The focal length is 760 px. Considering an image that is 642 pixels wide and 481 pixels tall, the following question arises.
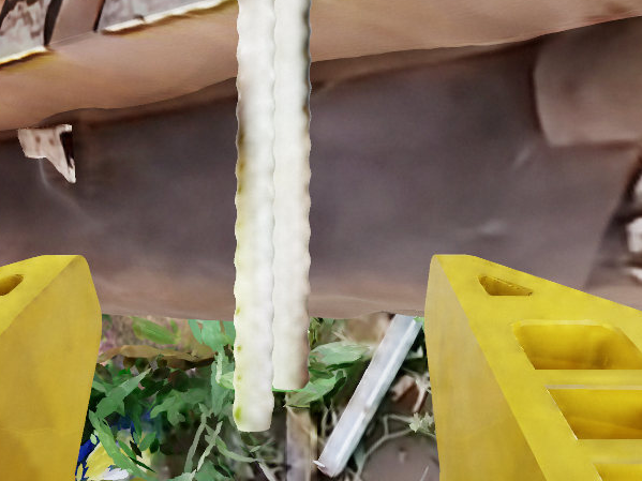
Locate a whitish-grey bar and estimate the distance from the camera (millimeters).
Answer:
[387,363], 1186 millimeters

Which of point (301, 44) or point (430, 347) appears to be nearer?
point (430, 347)

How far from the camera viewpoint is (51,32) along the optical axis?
22.4 cm

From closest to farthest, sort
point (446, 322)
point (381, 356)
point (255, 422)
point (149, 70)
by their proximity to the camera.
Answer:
point (446, 322) → point (255, 422) → point (149, 70) → point (381, 356)

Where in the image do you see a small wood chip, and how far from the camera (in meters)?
(50, 137), 0.286 meters

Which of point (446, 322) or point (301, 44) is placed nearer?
point (446, 322)

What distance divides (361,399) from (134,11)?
105.8cm

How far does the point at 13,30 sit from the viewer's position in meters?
0.235

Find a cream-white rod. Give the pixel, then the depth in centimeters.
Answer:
(258, 164), 16.0 centimeters

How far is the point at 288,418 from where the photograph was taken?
129.2 cm

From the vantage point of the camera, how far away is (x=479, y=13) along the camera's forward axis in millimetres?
179

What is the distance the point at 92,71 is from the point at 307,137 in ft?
0.368

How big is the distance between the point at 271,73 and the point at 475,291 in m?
0.093

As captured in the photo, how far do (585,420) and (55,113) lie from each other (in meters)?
0.271

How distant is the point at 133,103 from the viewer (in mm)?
279

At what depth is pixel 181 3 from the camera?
195 millimetres

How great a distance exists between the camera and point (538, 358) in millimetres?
82

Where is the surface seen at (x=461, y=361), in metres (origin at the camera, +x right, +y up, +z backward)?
(0.015, -0.013, -0.082)

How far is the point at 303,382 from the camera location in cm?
16.2

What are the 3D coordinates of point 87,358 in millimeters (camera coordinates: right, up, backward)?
(-31, -16, -101)
